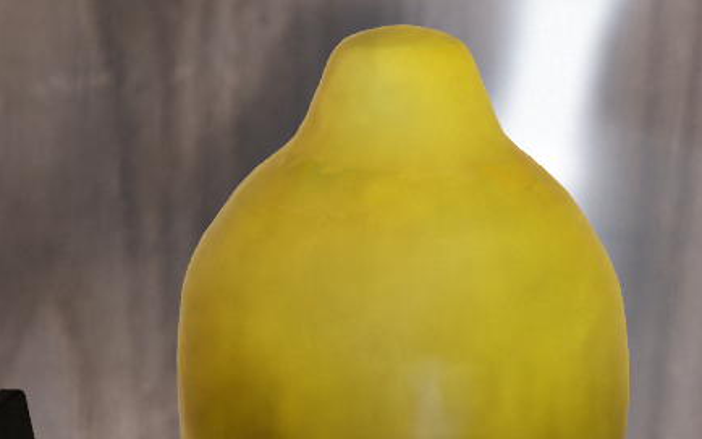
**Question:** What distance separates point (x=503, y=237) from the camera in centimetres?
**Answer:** 9

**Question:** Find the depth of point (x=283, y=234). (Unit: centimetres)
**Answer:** 10

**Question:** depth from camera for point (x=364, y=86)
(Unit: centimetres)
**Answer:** 10

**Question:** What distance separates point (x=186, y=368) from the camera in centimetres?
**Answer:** 10

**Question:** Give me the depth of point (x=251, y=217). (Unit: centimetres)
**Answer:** 10

